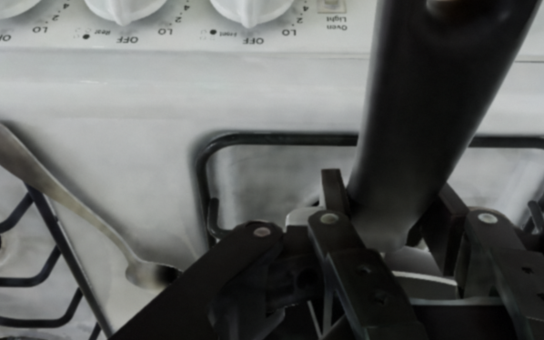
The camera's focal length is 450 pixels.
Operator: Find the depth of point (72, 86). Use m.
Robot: Approximately 0.242 meters.
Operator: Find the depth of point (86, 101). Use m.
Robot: Approximately 0.244 meters.
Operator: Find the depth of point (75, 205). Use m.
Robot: Approximately 0.290 meters.
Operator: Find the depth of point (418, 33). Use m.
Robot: Approximately 0.082 meters.
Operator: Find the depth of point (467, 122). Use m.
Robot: Approximately 0.099 meters.
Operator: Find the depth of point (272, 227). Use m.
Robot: Approximately 0.121 meters.
